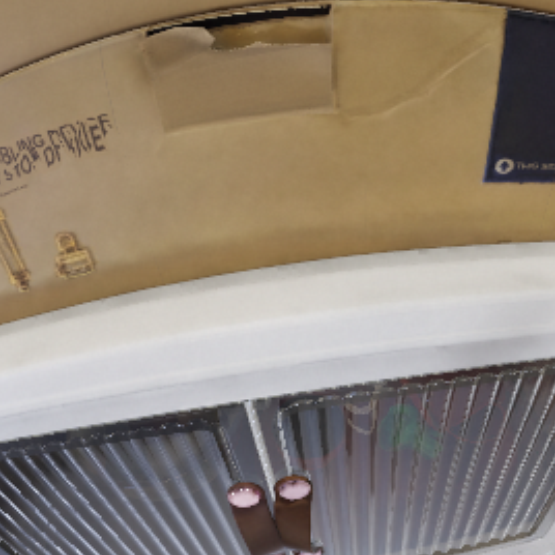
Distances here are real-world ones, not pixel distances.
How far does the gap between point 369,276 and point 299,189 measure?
0.044 metres

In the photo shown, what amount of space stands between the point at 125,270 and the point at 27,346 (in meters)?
0.052

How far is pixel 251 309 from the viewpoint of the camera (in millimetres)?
163

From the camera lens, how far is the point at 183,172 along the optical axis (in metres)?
0.176

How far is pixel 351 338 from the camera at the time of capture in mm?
162

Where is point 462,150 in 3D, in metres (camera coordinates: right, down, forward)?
(0.071, -0.054, 0.177)

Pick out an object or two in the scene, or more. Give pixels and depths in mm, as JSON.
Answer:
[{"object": "cardboard box", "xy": [9, 203], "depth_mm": 172}]

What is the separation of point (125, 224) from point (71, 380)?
6.3 centimetres

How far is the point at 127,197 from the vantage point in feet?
0.586

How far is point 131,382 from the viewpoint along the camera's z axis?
164mm

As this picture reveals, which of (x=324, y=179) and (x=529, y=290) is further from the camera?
(x=324, y=179)

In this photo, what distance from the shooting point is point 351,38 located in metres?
0.151

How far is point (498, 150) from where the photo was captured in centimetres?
17.7

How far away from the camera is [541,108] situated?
0.544 ft

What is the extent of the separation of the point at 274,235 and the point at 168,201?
0.148 ft

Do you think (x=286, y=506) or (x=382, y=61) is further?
(x=286, y=506)

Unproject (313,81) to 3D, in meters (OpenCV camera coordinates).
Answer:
(0.010, -0.069, 0.158)
